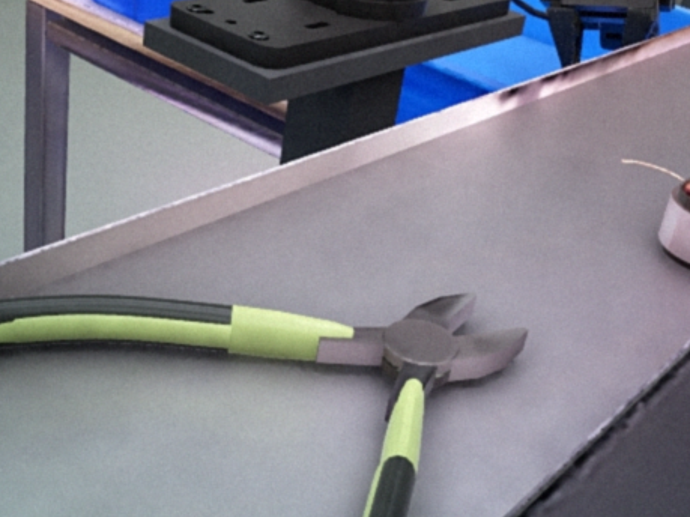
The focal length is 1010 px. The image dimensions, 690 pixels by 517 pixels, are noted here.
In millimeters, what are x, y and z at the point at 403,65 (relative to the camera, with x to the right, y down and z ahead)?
(29, -95, 491)

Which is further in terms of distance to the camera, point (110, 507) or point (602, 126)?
point (602, 126)

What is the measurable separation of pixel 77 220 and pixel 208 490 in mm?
1791

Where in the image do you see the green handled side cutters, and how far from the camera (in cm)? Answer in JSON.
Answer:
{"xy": [415, 364], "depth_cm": 26.3}

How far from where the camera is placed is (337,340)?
0.268 m

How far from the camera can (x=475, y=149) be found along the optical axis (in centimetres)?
42.0

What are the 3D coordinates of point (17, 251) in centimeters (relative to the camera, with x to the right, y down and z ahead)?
(-58.0, -1.4, 182.5)

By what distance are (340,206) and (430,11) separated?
19.0 cm

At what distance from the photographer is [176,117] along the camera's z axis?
2437 millimetres

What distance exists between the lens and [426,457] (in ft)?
0.816

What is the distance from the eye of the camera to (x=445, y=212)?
0.365 metres

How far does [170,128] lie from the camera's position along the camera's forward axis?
93.66 inches

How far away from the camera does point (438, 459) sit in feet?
0.816

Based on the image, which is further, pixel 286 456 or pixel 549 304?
pixel 549 304

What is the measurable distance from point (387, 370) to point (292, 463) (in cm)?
4.1

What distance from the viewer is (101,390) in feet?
0.832

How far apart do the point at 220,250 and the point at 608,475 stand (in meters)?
0.143

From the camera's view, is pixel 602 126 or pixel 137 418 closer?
pixel 137 418
